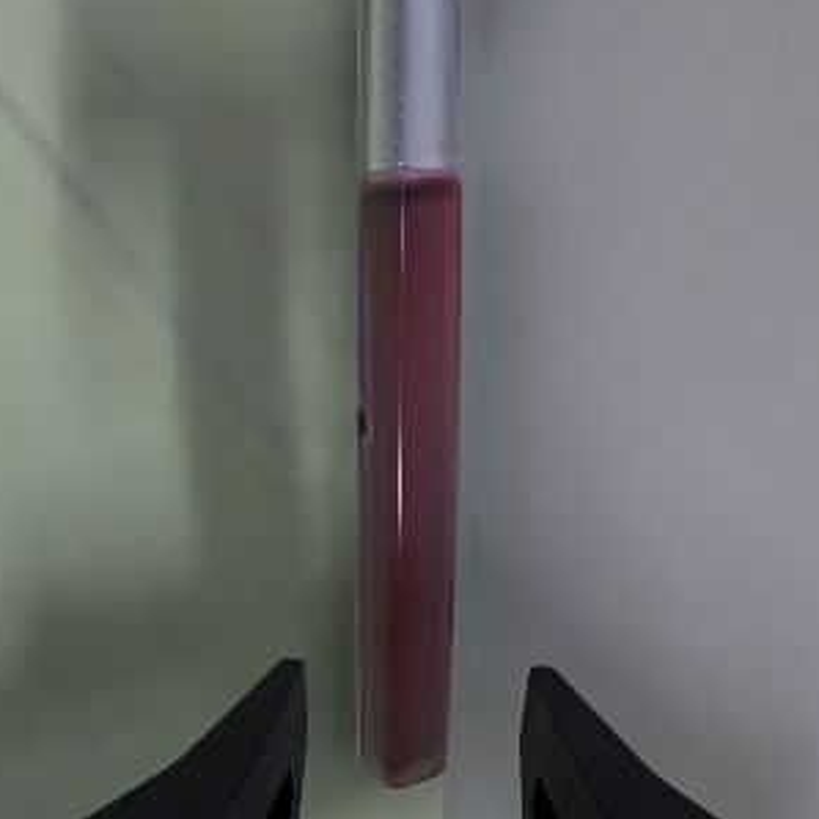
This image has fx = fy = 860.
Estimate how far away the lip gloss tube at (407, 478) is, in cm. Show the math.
Actual span ≈ 1.5 cm
Endpoints: (354, 478), (458, 478)
Apparent span = 458 − 354 = 104 px
Depth = focal length × actual span / apparent span = 860 × 1.5 / 104 = 12.4 cm
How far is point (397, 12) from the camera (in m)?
0.109
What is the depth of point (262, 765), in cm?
7.9
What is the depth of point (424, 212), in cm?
11.5
